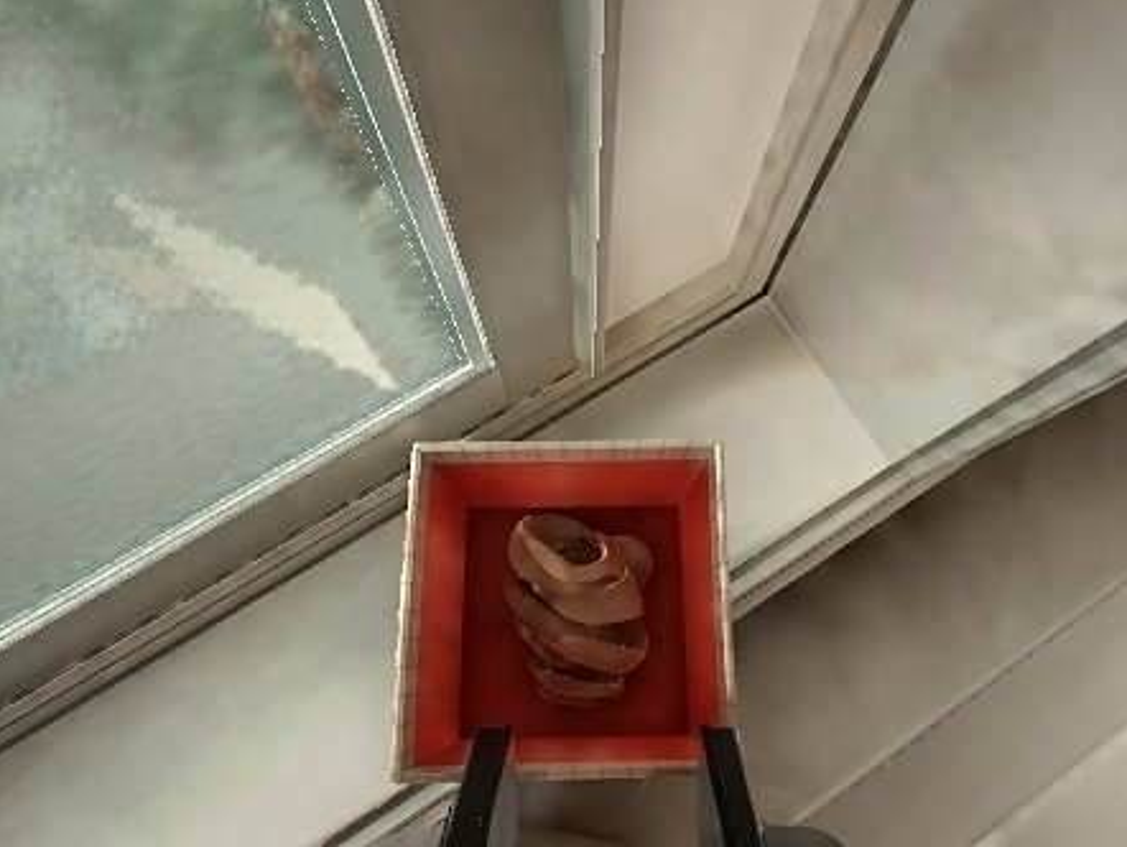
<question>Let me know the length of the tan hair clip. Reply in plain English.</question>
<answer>Based on the photo, the length of the tan hair clip is estimated at 5.1 cm.</answer>
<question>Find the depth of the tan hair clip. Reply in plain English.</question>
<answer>From the lens, the tan hair clip is about 22.7 cm away.</answer>
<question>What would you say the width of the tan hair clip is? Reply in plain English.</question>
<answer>The estimated width of the tan hair clip is 3.5 cm.</answer>
